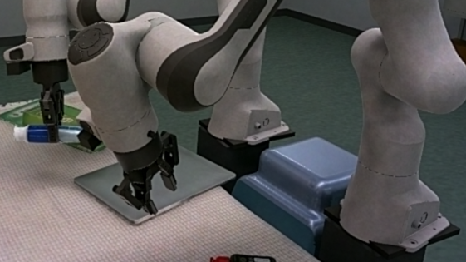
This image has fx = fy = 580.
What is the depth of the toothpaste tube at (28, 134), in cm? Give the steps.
Physical size ≈ 7.4 cm
Edge pixels: (13, 134), (48, 134)
Apparent size = 48 − 13 = 35 px
Distance from the camera = focal length × physical size ÷ apparent size = 580 × 7.4 ÷ 35 = 122.6 cm
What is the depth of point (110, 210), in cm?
118.3
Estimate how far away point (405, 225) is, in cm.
108.1
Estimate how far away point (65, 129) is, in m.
1.213
